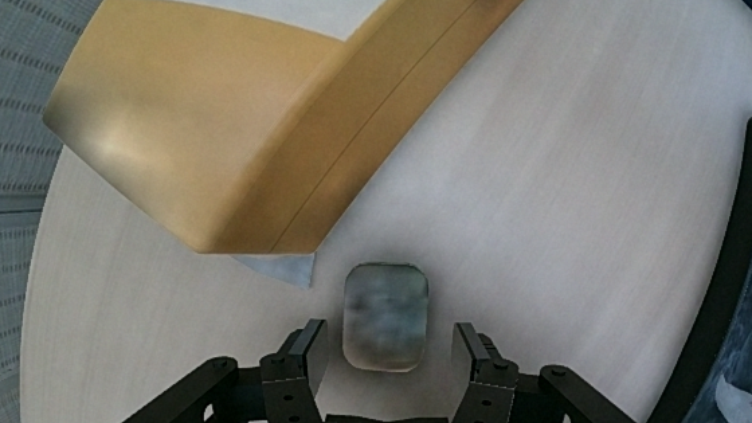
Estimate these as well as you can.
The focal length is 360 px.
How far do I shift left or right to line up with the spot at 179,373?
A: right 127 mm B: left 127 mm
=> B
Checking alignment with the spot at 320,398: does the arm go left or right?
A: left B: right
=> A
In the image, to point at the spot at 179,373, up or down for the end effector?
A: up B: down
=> B
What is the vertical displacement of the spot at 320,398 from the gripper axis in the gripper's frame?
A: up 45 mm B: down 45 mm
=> B
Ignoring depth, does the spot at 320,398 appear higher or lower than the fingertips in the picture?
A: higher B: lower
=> B
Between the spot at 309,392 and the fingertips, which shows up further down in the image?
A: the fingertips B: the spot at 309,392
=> B
